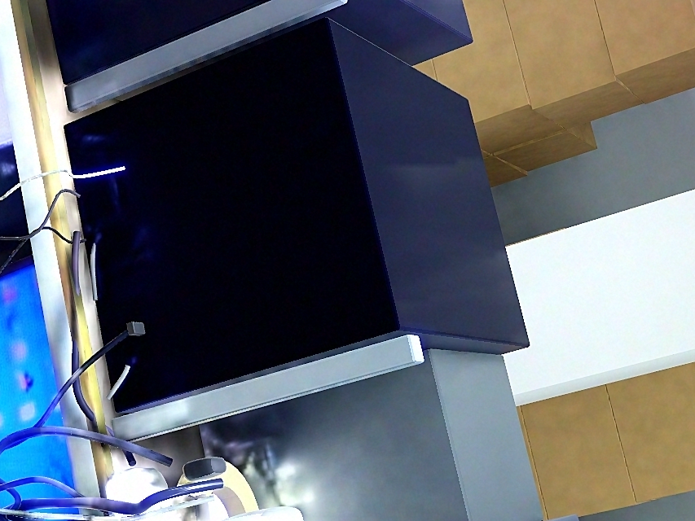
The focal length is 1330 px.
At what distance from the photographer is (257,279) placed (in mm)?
1296

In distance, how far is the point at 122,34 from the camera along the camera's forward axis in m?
1.413

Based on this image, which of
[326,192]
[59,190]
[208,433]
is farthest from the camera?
[208,433]

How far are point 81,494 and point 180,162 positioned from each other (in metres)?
0.344

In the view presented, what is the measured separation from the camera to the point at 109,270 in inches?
54.07

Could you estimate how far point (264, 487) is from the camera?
4.734ft

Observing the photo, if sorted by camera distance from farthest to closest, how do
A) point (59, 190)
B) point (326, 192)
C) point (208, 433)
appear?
1. point (208, 433)
2. point (59, 190)
3. point (326, 192)

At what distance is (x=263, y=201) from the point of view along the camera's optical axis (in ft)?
4.269

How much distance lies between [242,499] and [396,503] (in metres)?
0.166

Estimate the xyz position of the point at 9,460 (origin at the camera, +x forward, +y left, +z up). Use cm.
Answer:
(150.3, 38.3, -22.7)

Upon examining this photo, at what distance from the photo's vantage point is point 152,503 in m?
1.206

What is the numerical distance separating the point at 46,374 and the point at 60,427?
0.619 ft

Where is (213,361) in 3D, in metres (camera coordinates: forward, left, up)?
(1.308, 0.132, -0.099)

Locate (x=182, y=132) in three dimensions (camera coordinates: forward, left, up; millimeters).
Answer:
(1351, 168, 130)

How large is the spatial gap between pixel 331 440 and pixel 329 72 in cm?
39.5

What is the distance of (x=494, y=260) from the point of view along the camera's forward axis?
154.0 cm

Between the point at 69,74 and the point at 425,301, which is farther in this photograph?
the point at 69,74

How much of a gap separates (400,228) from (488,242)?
0.865 feet

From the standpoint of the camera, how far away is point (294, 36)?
130.4 cm

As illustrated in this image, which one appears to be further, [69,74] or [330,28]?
[69,74]

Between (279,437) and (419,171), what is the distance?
1.066 feet

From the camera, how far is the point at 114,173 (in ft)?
4.537
